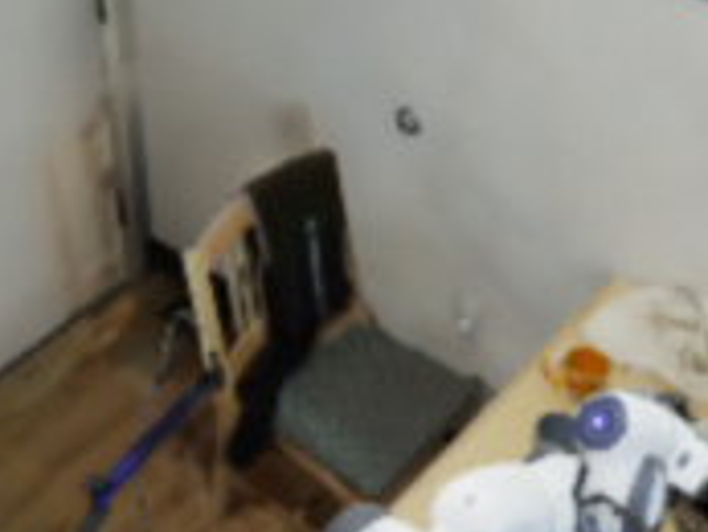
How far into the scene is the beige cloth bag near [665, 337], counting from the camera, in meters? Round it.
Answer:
2.4 metres
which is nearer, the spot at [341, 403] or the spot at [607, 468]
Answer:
the spot at [607, 468]
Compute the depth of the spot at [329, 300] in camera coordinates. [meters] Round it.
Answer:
2.9 metres
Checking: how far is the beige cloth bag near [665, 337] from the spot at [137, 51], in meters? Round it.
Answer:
1.6 metres
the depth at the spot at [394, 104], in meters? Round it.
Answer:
2.8 metres
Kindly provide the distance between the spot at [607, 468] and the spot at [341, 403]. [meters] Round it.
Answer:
1.3 metres
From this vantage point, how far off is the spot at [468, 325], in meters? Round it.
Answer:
3.0 metres
